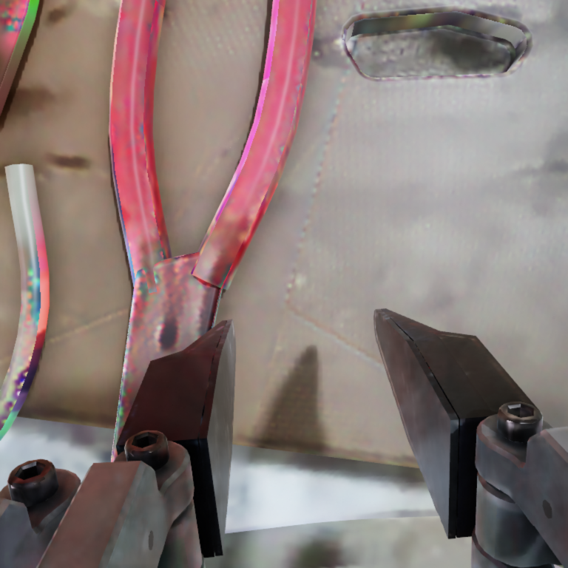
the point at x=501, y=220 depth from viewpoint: 18.0 centimetres
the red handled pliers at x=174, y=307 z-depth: 17.0 centimetres
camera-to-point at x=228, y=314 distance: 18.2 centimetres
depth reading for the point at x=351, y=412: 18.2 centimetres
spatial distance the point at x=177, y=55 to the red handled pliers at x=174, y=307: 7.8 centimetres
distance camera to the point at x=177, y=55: 18.0 centimetres
